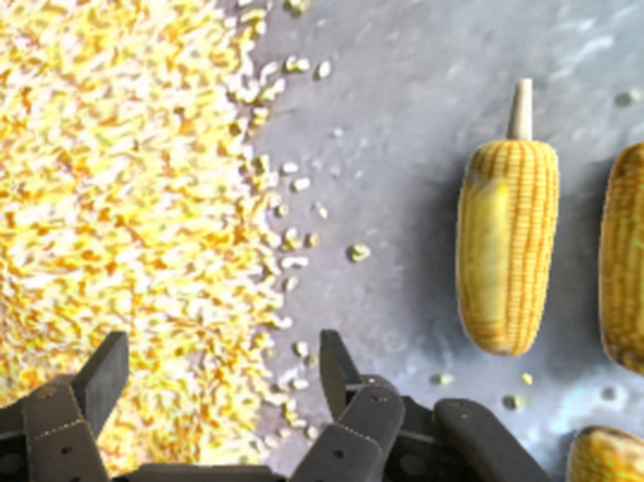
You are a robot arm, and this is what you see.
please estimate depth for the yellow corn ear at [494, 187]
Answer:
11.5 inches
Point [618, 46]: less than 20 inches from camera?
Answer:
yes
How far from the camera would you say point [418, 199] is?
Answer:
13.7 inches
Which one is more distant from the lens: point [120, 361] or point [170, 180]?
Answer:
point [170, 180]
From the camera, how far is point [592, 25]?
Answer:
12.3 inches
